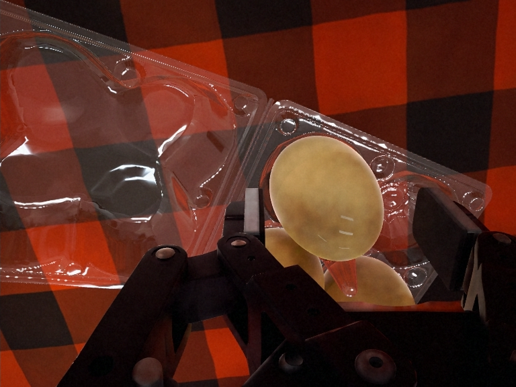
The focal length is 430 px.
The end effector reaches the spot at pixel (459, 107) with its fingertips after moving 6.4 cm to the right, 2.9 cm up and 4.6 cm forward.
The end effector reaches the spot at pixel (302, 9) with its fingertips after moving 1.1 cm to the left, 7.1 cm up and 4.6 cm forward.
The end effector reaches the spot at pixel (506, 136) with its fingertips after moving 9.0 cm to the right, 1.5 cm up and 4.6 cm forward.
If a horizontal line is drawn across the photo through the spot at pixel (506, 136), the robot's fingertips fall below it.
